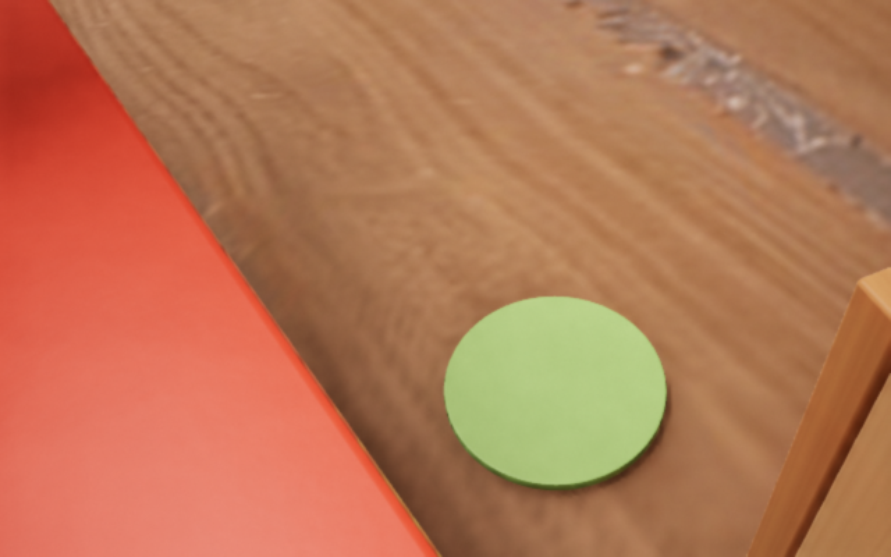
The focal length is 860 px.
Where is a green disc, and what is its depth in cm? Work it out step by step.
Position in the image: (532, 365)
Opposite edges: (444, 393), (666, 393)
Span in pixels = 666 − 444 = 222 px
Physical span ≈ 4.3 cm
Distance from the camera = focal length × physical span ÷ span in pixels = 860 × 4.3 ÷ 222 = 16.7 cm
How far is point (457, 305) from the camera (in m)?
0.189
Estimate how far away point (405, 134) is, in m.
0.227
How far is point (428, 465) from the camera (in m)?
0.166
